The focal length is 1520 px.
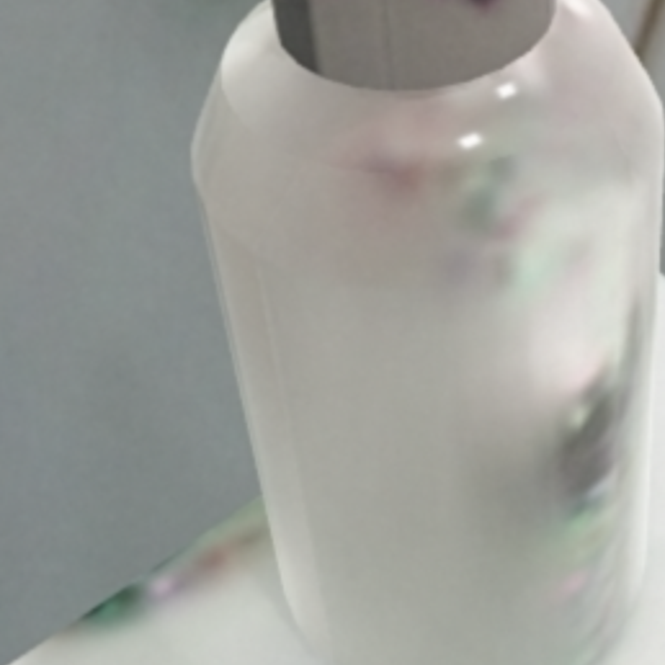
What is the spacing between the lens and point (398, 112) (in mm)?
116

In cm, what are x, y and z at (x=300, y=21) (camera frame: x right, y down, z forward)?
(-0.2, -2.4, 11.6)

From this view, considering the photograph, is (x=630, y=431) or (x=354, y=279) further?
(x=630, y=431)

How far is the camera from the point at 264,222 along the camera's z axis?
0.12 m

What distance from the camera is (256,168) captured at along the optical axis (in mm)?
121

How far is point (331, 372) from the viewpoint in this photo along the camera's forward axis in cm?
12.7

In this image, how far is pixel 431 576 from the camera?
0.469ft

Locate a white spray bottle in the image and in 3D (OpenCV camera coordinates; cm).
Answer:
(460, 514), at (1.1, 1.6, 13.6)

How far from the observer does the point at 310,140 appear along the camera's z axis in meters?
0.12

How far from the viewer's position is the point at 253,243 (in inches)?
4.82

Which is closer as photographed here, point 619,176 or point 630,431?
point 619,176

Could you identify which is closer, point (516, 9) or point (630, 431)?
point (516, 9)

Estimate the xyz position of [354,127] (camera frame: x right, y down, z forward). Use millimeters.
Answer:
(2, -16, 117)

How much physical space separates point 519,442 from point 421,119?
0.03 m

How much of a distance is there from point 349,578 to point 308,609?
14mm

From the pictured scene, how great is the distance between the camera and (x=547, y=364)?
126mm

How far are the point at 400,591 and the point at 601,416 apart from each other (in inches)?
1.06

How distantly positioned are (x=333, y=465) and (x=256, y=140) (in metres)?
0.03
